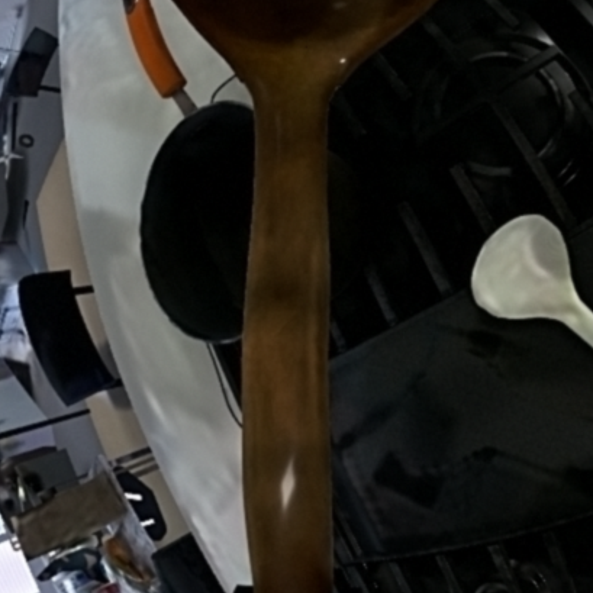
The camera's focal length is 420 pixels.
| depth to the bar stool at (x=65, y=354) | 90.6 cm. |
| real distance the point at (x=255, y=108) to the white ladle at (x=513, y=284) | 26.9 cm. |
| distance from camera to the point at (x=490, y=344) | 31.4 cm. |
